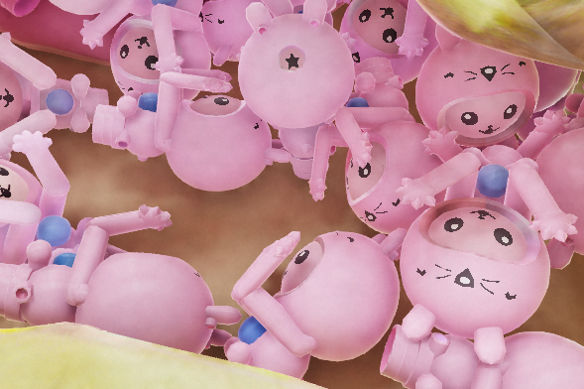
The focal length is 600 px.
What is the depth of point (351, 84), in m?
0.304
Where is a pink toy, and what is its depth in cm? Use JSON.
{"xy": [228, 149], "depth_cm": 30.2}
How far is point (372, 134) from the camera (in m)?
0.296
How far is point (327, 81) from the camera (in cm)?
28.9
